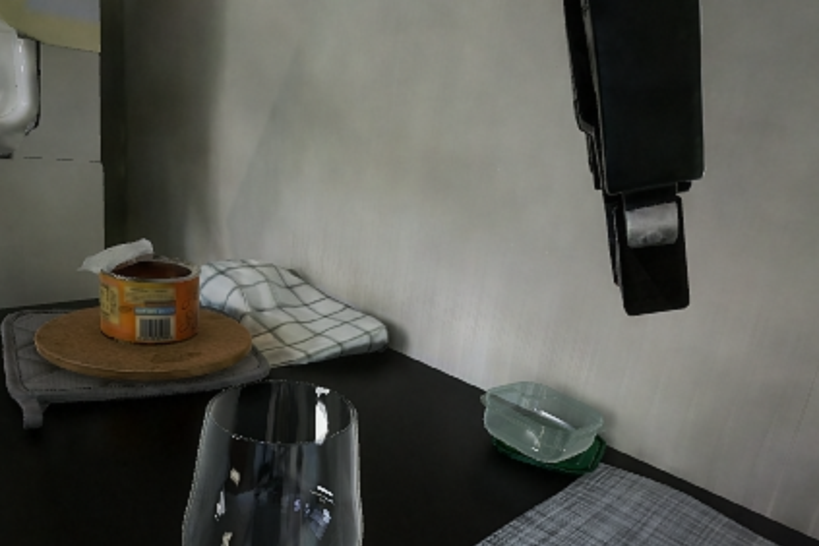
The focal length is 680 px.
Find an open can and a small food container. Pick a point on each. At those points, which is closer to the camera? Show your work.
Open can: pixel (159, 289), depth ≈ 59.3 cm
Small food container: pixel (515, 423), depth ≈ 52.9 cm
Depths: 52.9 < 59.3
Closer to the camera: small food container
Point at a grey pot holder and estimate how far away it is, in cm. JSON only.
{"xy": [26, 363], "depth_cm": 56.6}
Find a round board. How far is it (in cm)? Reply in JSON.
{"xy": [68, 347], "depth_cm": 57.8}
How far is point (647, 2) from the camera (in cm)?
16.8
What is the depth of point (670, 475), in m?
0.565
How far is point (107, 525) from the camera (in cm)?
40.0
